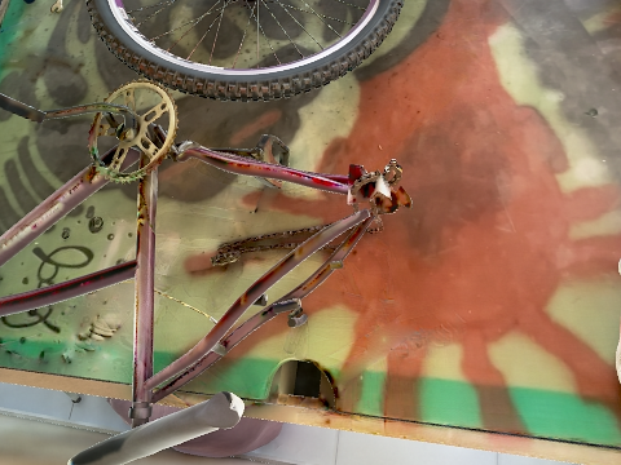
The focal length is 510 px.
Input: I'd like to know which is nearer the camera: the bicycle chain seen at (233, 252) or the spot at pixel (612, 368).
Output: The nearer one is the spot at pixel (612, 368).
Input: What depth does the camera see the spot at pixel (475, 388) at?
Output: 792 millimetres.
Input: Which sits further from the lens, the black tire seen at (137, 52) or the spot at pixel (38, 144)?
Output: The spot at pixel (38, 144) is more distant.
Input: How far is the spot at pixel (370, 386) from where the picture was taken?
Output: That's 831 millimetres.
